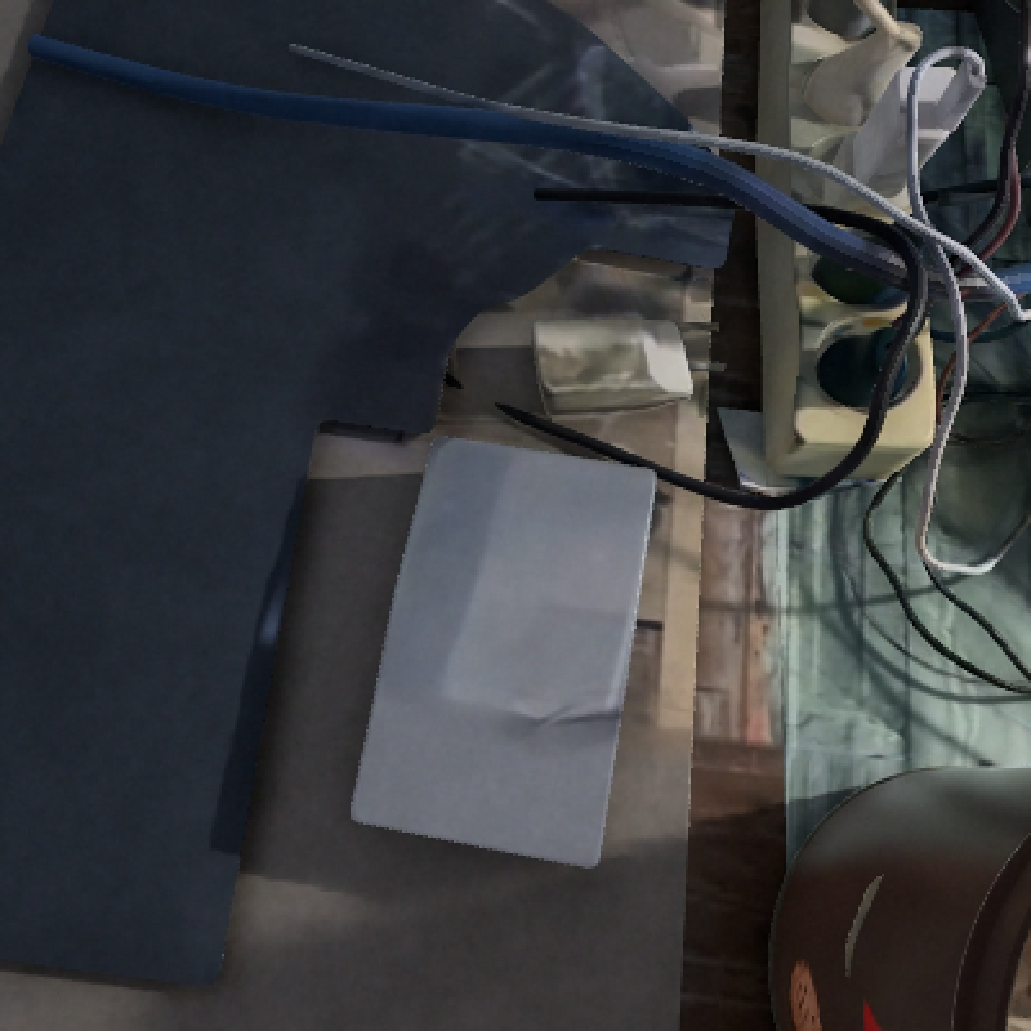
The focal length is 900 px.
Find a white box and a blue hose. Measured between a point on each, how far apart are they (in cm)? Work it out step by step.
White box: at (480, 733), depth ~ 29.6 cm
Blue hose: at (890, 271), depth ~ 30.3 cm
Gap in the image plane ~ 20.6 cm
Depth gap = 30.3 - 29.6 = 0.7 cm
Distance = sqrt(gap in the image plane**2 + depth gap**2) = sqrt(20.6**2 + 0.7**2) = 20.6 cm
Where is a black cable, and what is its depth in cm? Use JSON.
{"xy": [851, 460], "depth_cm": 29.6}
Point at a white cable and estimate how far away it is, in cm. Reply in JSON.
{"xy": [936, 452], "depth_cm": 30.6}
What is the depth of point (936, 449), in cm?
30.5
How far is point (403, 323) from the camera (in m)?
0.38
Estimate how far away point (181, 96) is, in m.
0.40
